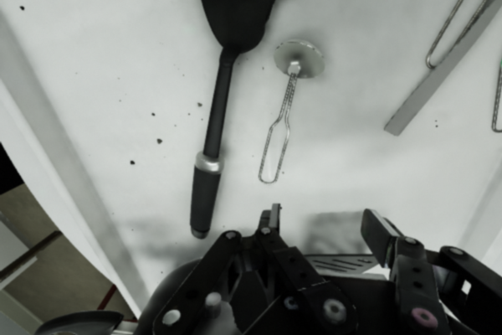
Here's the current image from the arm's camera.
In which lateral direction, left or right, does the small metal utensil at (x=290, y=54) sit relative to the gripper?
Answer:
left
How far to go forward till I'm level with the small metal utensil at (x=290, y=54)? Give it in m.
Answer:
0.028 m
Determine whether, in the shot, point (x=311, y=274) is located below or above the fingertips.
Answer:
below
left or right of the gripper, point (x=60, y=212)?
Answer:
left
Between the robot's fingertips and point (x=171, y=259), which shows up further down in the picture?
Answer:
point (x=171, y=259)
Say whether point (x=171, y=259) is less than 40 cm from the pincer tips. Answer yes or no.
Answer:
yes
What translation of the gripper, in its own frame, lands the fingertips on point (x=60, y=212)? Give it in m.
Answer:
left by 0.311 m, down by 0.048 m and forward by 0.077 m
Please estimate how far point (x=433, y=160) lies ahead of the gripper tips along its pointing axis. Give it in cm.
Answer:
5.2 cm
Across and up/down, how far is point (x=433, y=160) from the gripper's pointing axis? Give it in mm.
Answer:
right by 109 mm and up by 33 mm
